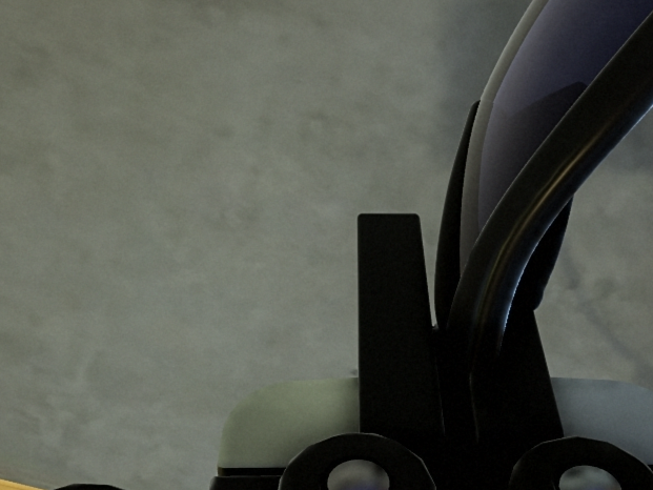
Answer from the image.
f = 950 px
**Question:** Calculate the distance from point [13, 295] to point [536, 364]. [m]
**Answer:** about 0.119 m

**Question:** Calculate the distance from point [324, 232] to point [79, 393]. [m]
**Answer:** about 0.062 m

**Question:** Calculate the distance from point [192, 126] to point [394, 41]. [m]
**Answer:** about 0.036 m

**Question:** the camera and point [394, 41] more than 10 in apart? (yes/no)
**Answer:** no

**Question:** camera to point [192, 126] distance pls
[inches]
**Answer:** about 6.2 in

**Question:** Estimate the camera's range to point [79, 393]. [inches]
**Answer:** about 7.4 in

